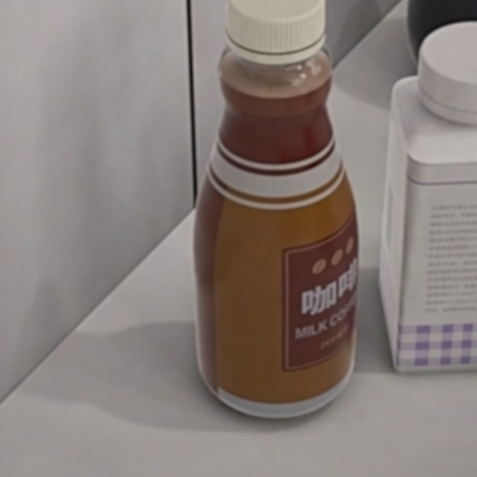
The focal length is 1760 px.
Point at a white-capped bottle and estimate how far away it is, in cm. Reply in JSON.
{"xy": [297, 25], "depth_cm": 55.1}
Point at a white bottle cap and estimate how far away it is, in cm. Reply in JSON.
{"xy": [455, 58], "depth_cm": 60.3}
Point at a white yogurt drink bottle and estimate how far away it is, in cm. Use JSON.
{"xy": [465, 176], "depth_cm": 60.4}
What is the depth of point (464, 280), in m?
0.631
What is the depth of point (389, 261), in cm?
66.5
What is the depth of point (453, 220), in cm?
61.5
